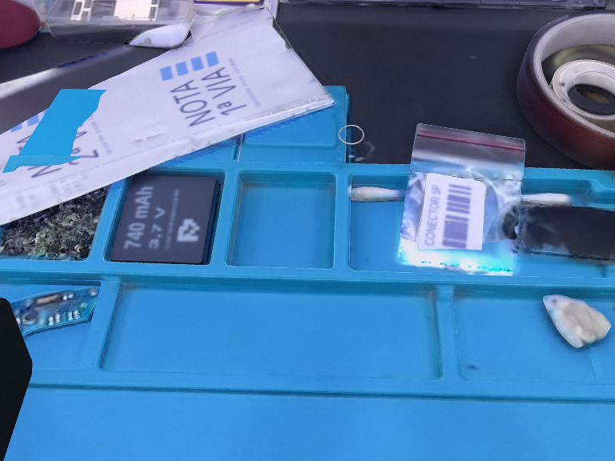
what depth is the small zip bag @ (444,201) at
Around 8.3 in.
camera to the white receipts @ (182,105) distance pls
Somewhere near 9.6 in.
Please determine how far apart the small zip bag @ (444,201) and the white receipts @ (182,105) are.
Looks like 4.5 in.
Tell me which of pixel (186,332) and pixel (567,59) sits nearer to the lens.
Pixel (186,332) is closer to the camera.
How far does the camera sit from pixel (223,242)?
It's about 7.9 in away.
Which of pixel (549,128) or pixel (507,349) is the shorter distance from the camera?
Pixel (507,349) is nearer the lens.
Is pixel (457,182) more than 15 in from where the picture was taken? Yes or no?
no
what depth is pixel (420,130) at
It's 8.6 in away.
